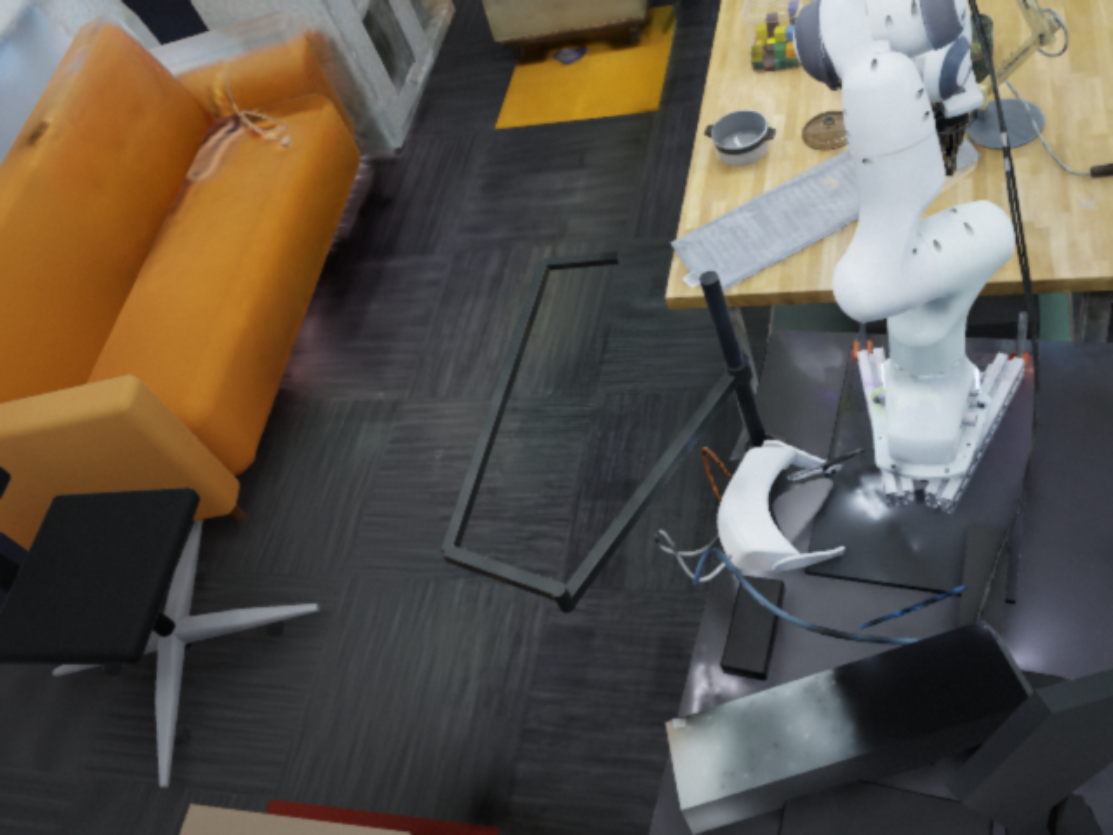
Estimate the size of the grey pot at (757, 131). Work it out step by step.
Actual size ~ 12.9 cm
Edge pixels: (716, 152), (768, 123)
Size in the image = sqrt((768 - 716)**2 + (152 - 123)**2) = 60 px
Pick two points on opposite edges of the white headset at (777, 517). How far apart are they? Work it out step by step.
Actual size ~ 22.4 cm
Edge pixels: (763, 441), (787, 570)
Size in the image = sqrt((787 - 763)**2 + (570 - 441)**2) = 131 px
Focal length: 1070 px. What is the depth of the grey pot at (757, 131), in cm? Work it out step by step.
Distance = focal length * actual size / size in the image = 1070 * 12.9 / 60 = 230.1 cm
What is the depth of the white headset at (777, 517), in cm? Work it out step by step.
Distance = focal length * actual size / size in the image = 1070 * 22.4 / 131 = 183.0 cm
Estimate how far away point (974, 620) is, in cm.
154.6
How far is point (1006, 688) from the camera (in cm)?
139.0
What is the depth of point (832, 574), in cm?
169.3
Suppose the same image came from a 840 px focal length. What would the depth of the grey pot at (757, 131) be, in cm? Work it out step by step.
Distance = focal length * actual size / size in the image = 840 * 12.9 / 60 = 180.6 cm
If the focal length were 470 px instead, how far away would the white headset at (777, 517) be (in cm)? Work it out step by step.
Distance = focal length * actual size / size in the image = 470 * 22.4 / 131 = 80.4 cm
